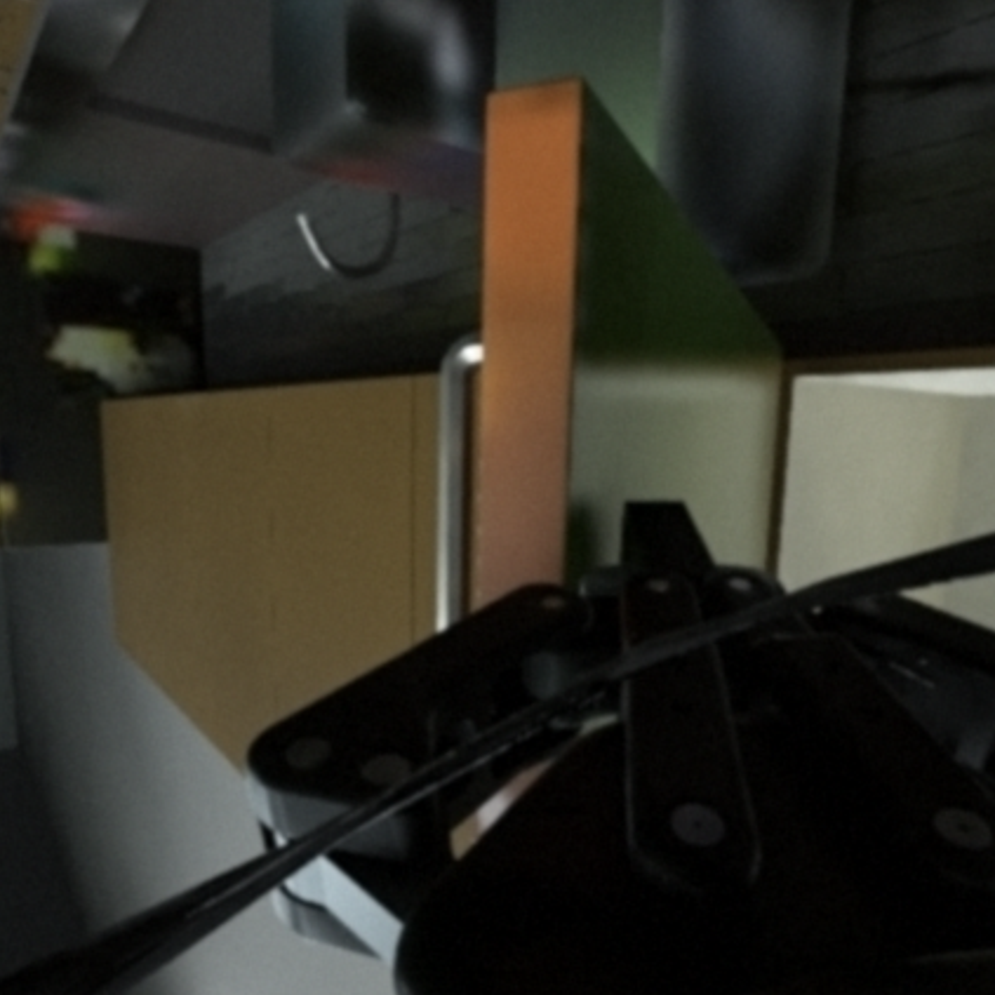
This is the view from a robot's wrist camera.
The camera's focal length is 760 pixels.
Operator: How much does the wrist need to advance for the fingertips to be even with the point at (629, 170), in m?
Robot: Around 0.027m.
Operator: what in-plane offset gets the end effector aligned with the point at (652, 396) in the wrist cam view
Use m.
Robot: 0.006m to the right, then 0.023m up.
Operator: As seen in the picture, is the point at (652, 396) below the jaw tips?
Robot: No.
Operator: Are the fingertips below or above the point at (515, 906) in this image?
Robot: Above.
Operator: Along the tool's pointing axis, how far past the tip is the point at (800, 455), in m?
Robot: Around 0.389m.
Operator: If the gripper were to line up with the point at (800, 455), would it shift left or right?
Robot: Right.
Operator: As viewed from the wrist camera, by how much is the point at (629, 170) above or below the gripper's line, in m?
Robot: 0.076m up.
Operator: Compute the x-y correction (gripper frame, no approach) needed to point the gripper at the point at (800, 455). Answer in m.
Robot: 0.186m to the right, then 0.109m down.
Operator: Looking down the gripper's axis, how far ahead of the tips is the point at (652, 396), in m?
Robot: Around 0.042m.
